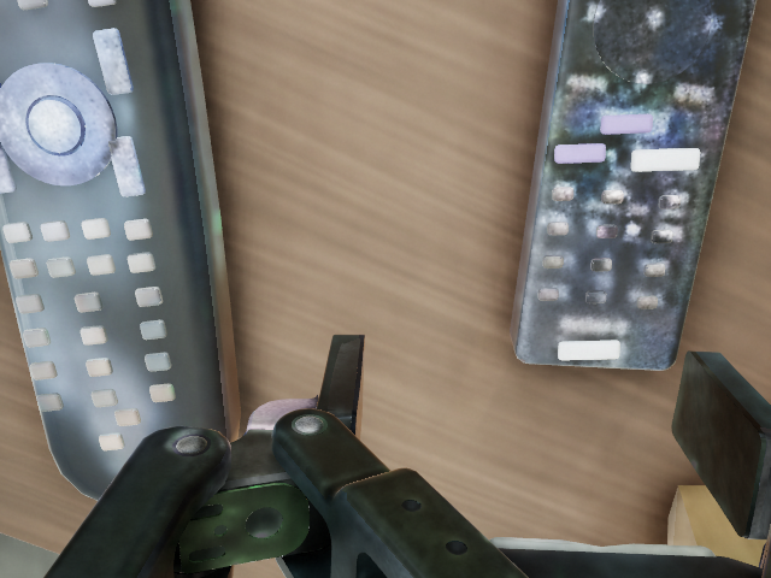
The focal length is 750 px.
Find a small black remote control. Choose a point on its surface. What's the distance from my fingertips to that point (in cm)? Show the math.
Where the fingertips would meet: pixel (516, 366), depth ≈ 17.4 cm
Small black remote control: pixel (607, 184), depth ≈ 18.3 cm
Forward = object depth − fingertip depth = 18.3 − 17.4 = 0.9 cm
Right of the fingertips ≈ 2.4 cm
Down from the fingertips ≈ -4.4 cm
Distance = √(forward² + right² + down²) = √(0.9² + 2.4² + (-4.4)²) = 5.1 cm
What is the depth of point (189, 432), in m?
0.117
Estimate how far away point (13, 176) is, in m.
0.179
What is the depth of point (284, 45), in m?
0.191
